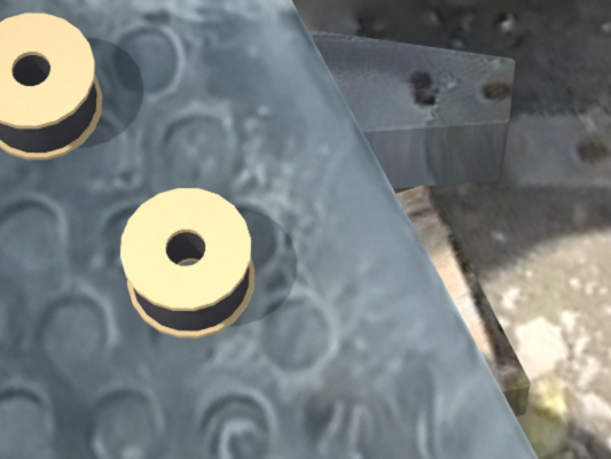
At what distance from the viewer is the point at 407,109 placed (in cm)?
151.4

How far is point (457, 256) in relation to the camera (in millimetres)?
1504

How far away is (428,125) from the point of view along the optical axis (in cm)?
151.0

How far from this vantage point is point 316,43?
153.4 cm

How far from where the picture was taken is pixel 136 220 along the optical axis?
19.82 inches

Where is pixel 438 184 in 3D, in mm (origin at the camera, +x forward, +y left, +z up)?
(1575, -83, 28)

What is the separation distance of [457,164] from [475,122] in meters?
0.050

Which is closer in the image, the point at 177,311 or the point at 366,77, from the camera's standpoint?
the point at 177,311

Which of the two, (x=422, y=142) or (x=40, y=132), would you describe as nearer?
(x=40, y=132)

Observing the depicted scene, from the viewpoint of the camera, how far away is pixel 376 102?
1.516m

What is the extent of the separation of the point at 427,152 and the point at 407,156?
0.012 m

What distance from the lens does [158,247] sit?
0.501 metres

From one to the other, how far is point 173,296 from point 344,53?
1.042 metres

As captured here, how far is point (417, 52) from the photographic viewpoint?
1531 millimetres

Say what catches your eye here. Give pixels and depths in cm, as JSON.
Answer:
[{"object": "short flanged cylinder", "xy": [183, 215], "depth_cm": 50.4}]

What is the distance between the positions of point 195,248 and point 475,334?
98.2cm

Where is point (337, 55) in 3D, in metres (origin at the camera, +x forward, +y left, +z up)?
(1.530, -0.019, 0.105)

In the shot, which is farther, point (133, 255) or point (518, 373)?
point (518, 373)
